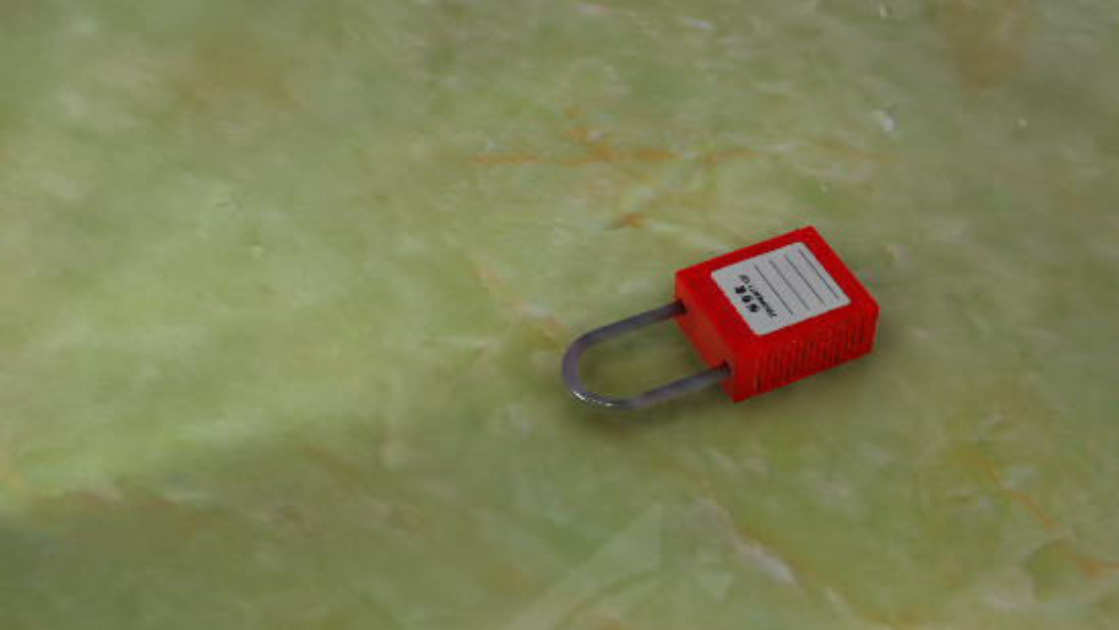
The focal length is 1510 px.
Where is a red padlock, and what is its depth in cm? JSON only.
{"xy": [795, 298], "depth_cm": 42.1}
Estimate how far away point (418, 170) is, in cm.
48.2
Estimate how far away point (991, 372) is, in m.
0.432
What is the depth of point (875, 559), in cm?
39.0
